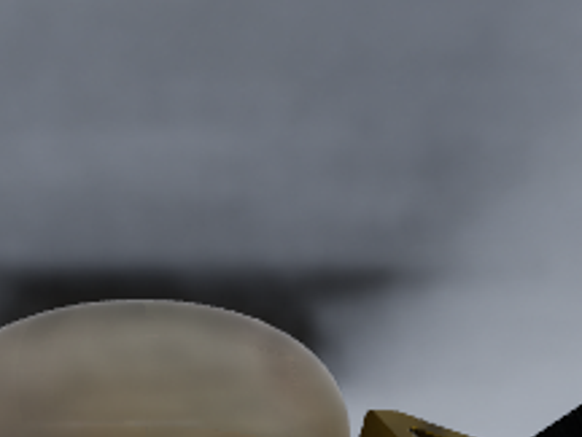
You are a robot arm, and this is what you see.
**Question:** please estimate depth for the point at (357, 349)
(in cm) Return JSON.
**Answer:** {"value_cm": 16.2}

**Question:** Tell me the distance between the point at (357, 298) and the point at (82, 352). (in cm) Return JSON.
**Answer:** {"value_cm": 6.3}

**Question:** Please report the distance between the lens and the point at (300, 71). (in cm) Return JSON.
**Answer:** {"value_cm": 8.8}

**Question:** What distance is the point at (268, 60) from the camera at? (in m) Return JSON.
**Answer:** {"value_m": 0.085}

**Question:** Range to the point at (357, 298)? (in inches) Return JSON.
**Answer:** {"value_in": 5.6}

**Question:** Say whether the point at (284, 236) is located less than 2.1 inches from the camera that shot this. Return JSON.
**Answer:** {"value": false}

